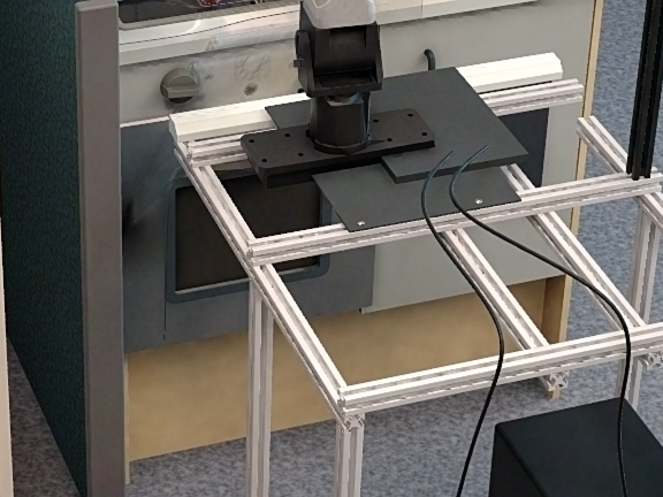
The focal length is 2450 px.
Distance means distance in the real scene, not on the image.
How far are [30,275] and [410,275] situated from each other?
1.592 ft

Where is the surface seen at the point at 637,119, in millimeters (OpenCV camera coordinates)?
(319, -135, 2560)

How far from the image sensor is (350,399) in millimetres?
2258

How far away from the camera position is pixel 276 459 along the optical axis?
124.38 inches

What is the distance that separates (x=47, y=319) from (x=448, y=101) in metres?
0.667

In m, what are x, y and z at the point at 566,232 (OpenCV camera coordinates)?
(0.243, -0.016, 2.536)

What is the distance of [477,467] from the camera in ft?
10.368

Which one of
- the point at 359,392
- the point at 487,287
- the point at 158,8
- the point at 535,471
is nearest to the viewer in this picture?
the point at 359,392

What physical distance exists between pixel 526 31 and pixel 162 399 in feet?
2.163

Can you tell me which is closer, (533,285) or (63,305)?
(63,305)

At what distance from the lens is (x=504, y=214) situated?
254.7 cm

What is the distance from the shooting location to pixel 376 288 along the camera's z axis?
10.064ft

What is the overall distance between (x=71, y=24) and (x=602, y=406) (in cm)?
71.7

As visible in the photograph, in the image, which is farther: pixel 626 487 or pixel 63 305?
pixel 63 305

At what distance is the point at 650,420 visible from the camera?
3255mm

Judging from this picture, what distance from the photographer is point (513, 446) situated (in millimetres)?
2640

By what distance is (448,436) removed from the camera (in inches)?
126.42

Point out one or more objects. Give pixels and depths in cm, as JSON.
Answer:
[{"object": "oven knob", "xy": [181, 90], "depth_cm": 277.3}]
